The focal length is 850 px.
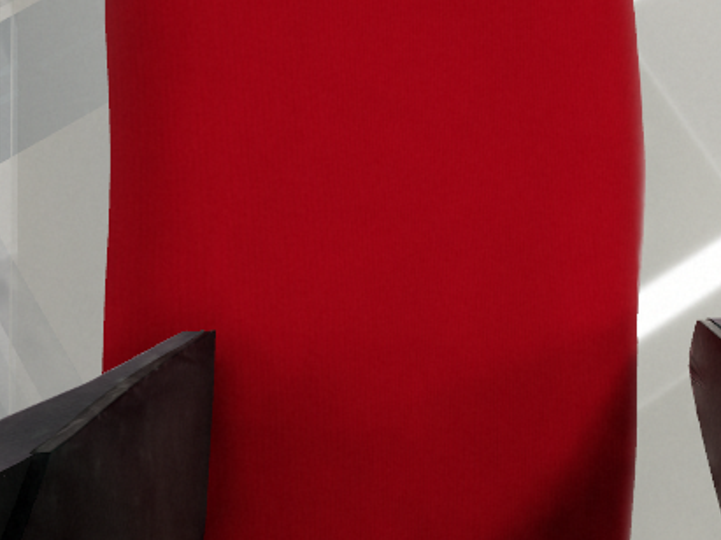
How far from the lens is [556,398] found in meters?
0.150

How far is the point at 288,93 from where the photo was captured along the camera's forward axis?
0.155 metres

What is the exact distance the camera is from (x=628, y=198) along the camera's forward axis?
163 millimetres

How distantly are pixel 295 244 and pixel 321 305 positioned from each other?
0.012m

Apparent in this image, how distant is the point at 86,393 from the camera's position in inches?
4.50

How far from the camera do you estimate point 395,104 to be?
0.518ft

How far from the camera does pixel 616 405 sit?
153 mm

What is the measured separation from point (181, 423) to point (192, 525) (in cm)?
1.7

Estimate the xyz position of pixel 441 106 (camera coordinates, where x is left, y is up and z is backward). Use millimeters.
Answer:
(-16, 31, -159)

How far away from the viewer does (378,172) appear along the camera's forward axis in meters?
0.155

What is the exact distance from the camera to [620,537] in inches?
6.00

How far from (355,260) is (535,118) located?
0.147 ft

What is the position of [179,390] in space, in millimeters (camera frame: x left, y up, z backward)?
(26, -18, -130)

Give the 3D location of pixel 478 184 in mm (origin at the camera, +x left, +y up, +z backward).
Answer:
(-23, 16, -157)

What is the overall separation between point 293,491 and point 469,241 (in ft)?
0.175

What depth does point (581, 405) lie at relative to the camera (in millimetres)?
150

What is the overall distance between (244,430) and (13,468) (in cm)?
5.5
